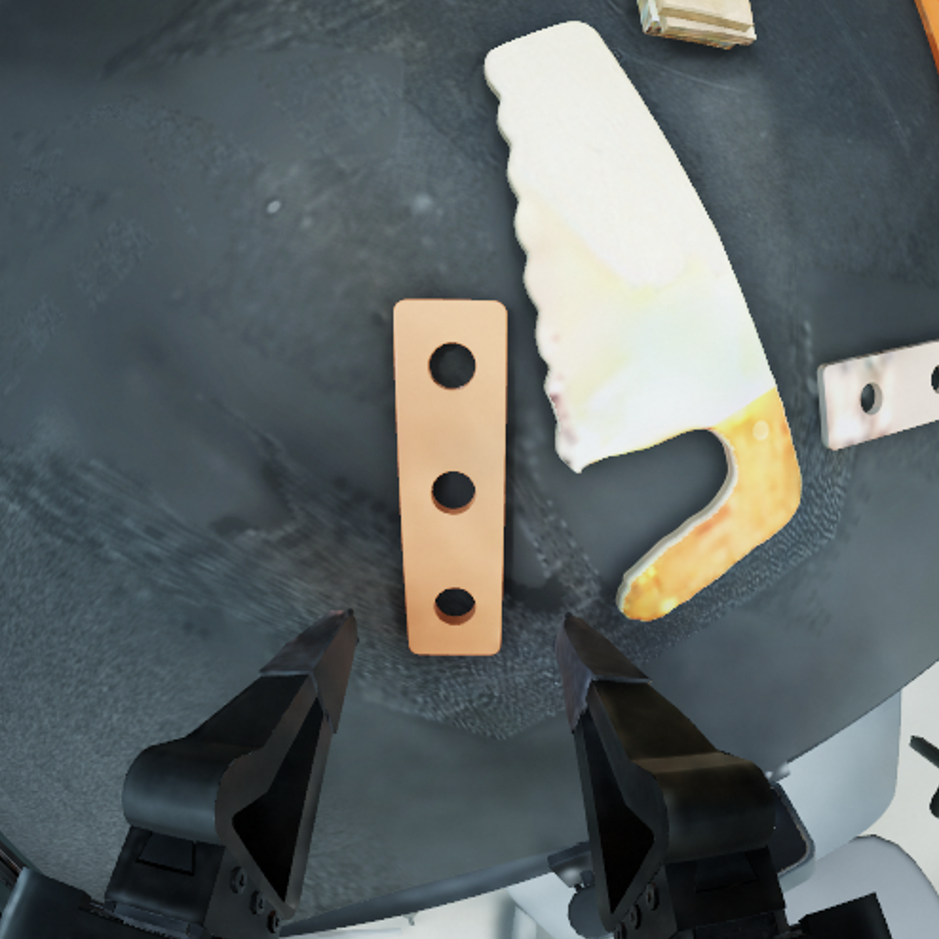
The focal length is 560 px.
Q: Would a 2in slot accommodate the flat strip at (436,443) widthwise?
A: Yes.
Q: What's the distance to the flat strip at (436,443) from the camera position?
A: 6.1in.
